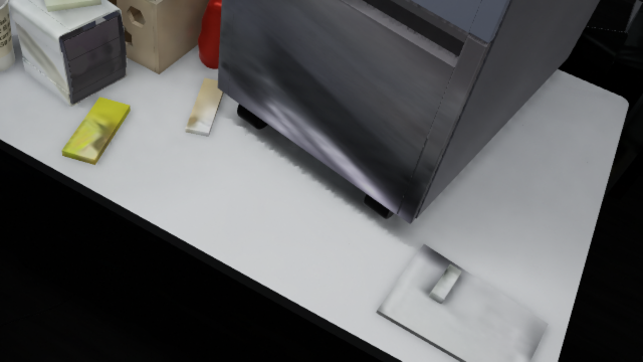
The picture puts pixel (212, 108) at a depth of 1070 millimeters.
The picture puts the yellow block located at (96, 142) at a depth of 978 millimeters.
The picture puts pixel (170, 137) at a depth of 1026 millimeters.
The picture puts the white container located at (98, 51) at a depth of 1000 millimeters.
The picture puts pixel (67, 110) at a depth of 1029 millimeters.
